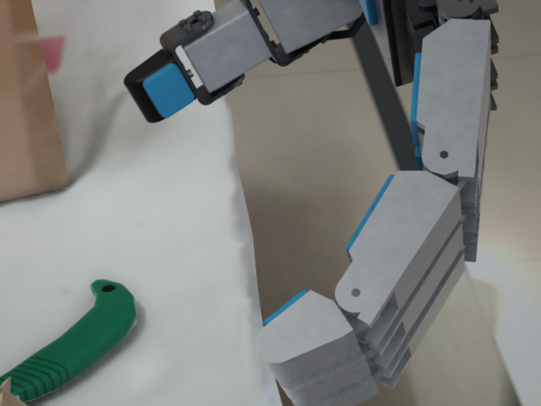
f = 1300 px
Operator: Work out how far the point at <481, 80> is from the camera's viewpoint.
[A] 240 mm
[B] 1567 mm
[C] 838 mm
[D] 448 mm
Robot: D
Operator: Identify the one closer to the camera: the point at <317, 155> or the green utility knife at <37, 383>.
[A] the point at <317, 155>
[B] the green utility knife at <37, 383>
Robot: B
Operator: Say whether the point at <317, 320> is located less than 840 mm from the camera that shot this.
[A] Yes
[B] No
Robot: A
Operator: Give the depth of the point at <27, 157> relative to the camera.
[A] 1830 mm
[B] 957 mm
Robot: B
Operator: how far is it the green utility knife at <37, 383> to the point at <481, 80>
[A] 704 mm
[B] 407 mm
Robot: B
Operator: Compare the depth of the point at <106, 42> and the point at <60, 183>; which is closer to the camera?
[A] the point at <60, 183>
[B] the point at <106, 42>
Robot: A
